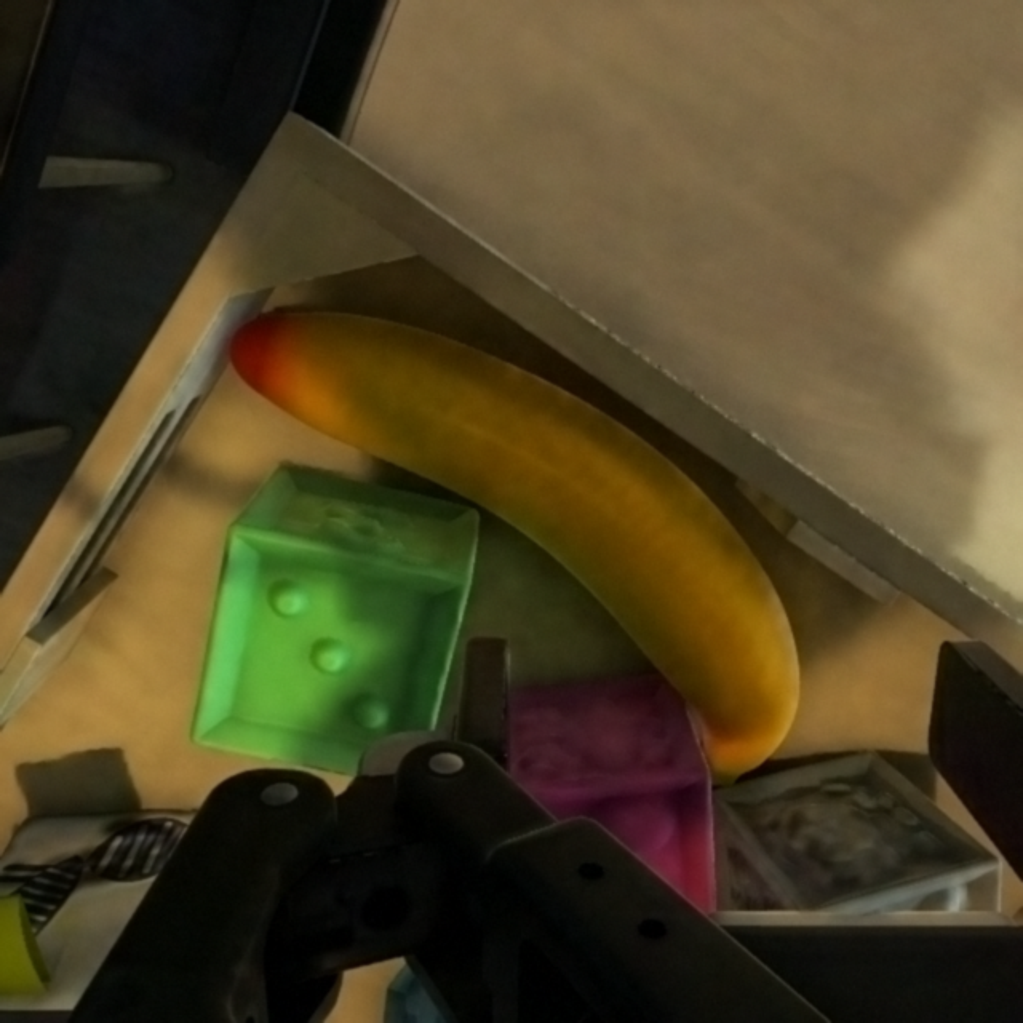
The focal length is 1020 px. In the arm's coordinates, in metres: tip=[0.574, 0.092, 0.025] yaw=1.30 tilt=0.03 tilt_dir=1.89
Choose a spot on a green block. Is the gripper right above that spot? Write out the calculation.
Green block: pixel (362, 577)
Going straight down, the gripper lands at: (652, 556)
Error right in the picture ≈ -0.066 m
Error up in the picture ≈ -0.001 m
Picture right, in the arm's axes = (cos(yaw), sin(yaw)) = (cos(1.30), sin(1.30)) = (0.267, 0.964)
Picture up, in the arm's axes = (-sin(yaw), cos(yaw)) = (-0.964, 0.267)
Move = error right * picture right + error up * picture up = -0.066 * (0.267, 0.964) + (-0.001) * (-0.964, 0.267) = (-0.017, -0.064) m
New position = tip + move = (0.574, 0.092) + (-0.017, -0.064) = (0.557, 0.028) m
Length of the move = sqrt((-0.017)^2 + (-0.064)^2) = 0.066 m
Lined up (within 0.02 m)? 0.066 >= 0.02, so no
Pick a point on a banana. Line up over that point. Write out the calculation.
Banana: pixel (422, 394)
Going straight down, the gripper lands at: (652, 556)
Error right in the picture ≈ -0.053 m
Error up in the picture ≈ 0.038 m
Picture right, in the arm's axes = (cos(yaw), sin(yaw)) = (cos(1.30), sin(1.30)) = (0.267, 0.964)
Picture up, in the arm's axes = (-sin(yaw), cos(yaw)) = (-0.964, 0.267)
Move = error right * picture right + error up * picture up = -0.053 * (0.267, 0.964) + 0.038 * (-0.964, 0.267) = (-0.051, -0.041) m
New position = tip + move = (0.574, 0.092) + (-0.051, -0.041) = (0.523, 0.051) m
Length of the move = sqrt((-0.051)^2 + (-0.041)^2) = 0.065 m
Lined up to begin with (within 0.02 m)? 0.065 >= 0.02, so no
